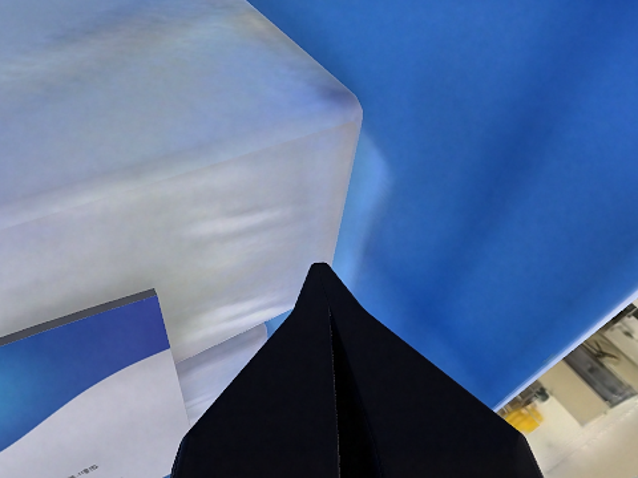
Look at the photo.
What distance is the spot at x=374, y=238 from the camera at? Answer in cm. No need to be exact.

12

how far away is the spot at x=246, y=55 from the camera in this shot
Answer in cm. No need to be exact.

11

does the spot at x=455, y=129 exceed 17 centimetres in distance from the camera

no

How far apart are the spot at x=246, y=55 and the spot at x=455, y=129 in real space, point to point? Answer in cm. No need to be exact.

6

